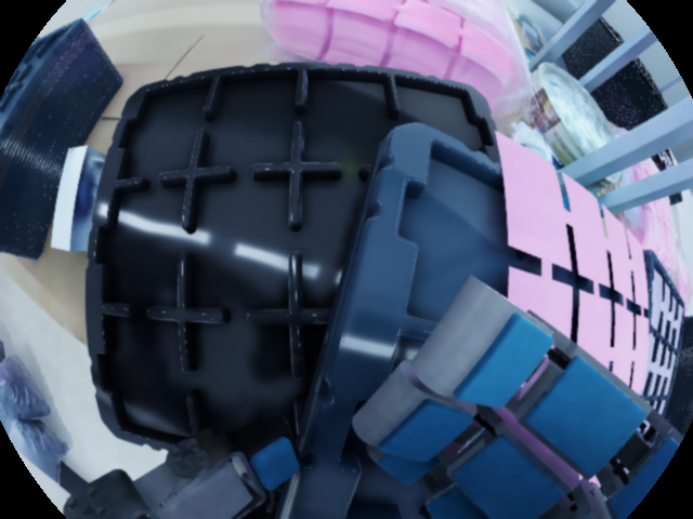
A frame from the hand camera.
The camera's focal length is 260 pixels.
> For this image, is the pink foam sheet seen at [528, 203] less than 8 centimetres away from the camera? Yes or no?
no
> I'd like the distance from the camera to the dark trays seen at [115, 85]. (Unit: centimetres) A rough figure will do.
25 centimetres
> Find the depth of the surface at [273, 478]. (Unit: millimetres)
73 millimetres
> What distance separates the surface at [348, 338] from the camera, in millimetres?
103 millimetres
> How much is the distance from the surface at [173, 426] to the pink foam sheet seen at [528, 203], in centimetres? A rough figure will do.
31 centimetres
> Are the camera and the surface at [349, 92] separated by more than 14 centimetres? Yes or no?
yes
